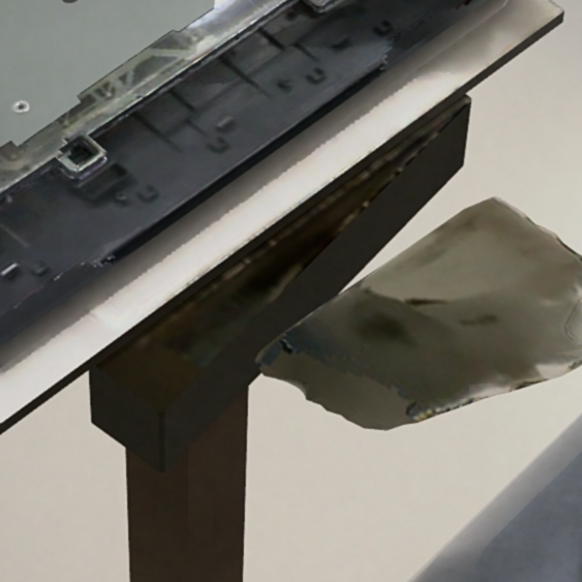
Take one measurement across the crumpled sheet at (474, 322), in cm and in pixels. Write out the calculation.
Physical size ≈ 8.2 cm
Edges: (425, 235), (513, 390)
Apparent size = √((513 - 425)² + (390 - 235)²) = 178 px
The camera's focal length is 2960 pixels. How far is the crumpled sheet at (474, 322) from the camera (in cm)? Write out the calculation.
Depth = focal length × physical size / apparent size = 2960 × 8.2 / 178 = 136.4 cm
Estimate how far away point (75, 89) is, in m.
1.261
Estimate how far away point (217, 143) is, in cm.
128.4
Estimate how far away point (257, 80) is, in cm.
130.6
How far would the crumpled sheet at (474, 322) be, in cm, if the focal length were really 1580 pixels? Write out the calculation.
Depth = focal length × physical size / apparent size = 1580 × 8.2 / 178 = 72.8 cm
